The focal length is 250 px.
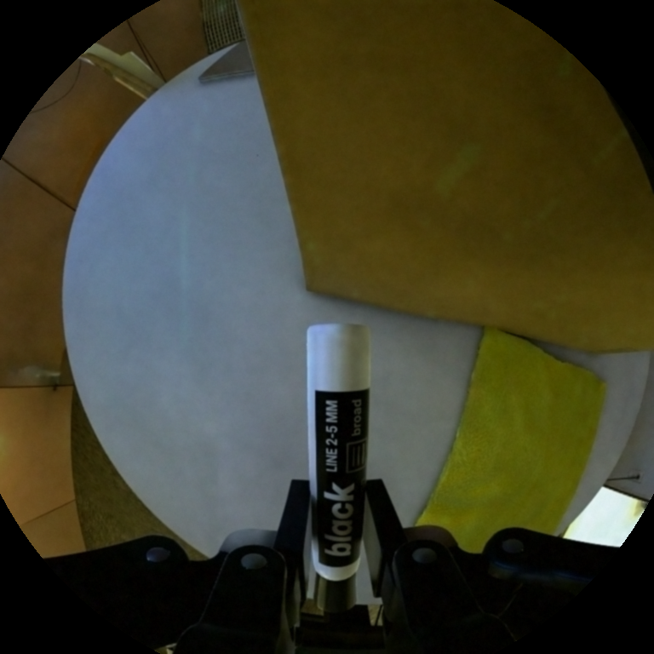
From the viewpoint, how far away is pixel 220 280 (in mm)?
247

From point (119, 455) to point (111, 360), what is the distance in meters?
0.124

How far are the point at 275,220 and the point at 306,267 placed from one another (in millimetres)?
111

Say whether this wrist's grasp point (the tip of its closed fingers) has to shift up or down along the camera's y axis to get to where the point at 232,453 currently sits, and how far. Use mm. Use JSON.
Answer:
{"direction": "down", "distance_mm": 67}

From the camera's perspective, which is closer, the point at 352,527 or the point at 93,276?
the point at 352,527

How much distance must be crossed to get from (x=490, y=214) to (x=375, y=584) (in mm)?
122

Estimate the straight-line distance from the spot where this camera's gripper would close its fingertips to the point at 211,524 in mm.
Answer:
258

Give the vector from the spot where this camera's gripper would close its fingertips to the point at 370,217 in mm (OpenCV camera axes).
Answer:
(15, -109, 27)

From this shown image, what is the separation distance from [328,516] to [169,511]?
0.989ft

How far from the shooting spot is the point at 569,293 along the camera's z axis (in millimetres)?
109

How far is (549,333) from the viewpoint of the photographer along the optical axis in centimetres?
20.3

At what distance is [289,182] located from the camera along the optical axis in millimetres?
85

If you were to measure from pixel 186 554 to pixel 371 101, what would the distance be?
0.107 m

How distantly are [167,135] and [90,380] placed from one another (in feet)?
1.321

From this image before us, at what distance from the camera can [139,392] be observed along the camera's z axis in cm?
23.0

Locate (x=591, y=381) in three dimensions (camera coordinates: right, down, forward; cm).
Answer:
(41.0, 8.5, 23.0)

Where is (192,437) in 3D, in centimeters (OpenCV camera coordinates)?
(-14.3, 11.7, 22.5)

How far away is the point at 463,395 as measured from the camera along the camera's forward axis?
0.234 m

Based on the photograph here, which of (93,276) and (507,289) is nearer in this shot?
(507,289)

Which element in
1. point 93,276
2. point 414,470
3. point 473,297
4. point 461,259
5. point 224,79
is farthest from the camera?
point 224,79

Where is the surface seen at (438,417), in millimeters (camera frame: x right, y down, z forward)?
(115, 93, 231)

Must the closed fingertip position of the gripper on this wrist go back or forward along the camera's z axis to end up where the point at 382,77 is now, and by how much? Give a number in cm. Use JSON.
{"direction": "back", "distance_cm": 3.8}

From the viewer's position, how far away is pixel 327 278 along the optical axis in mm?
196

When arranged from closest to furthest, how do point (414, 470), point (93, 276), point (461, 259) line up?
point (461, 259), point (414, 470), point (93, 276)

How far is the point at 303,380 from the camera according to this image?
23.5cm

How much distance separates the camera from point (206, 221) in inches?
10.09

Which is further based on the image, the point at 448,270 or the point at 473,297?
the point at 473,297
